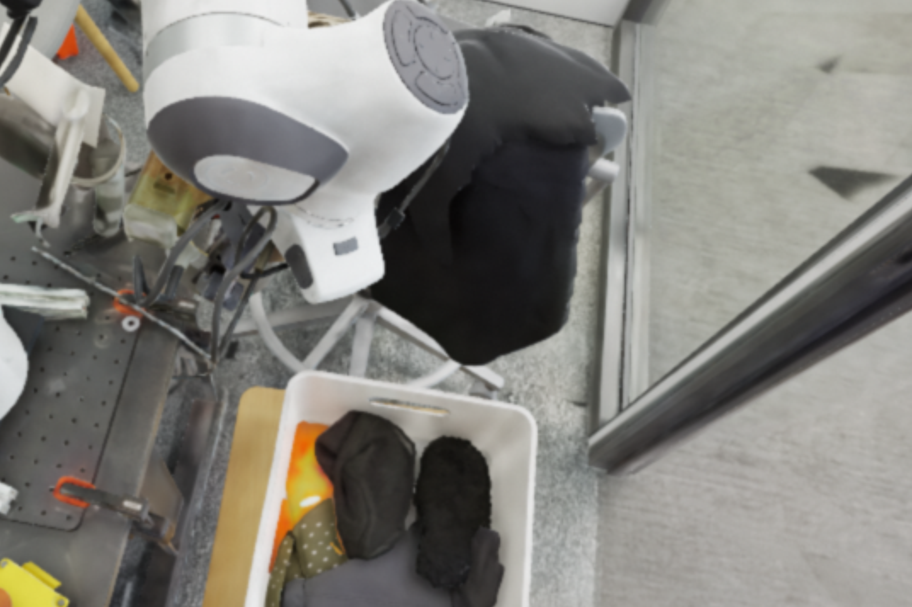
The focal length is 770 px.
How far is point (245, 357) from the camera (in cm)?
179.5
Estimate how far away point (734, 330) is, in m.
1.215
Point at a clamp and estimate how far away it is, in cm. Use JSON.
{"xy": [142, 517], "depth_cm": 77.9}
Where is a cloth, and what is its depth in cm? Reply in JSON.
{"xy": [313, 551], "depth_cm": 90.5}
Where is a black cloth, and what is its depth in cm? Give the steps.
Position in the image: (370, 473)
Edge pixels: (353, 410), (393, 547)
Apparent size = √((393 - 353)² + (547 - 410)²) = 143 px
Actual size ≈ 17.3 cm
Distance = focal length × actual size / apparent size = 770 × 17.3 / 143 = 93.2 cm
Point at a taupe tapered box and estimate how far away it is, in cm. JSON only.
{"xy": [22, 124], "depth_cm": 76.5}
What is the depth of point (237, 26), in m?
0.399
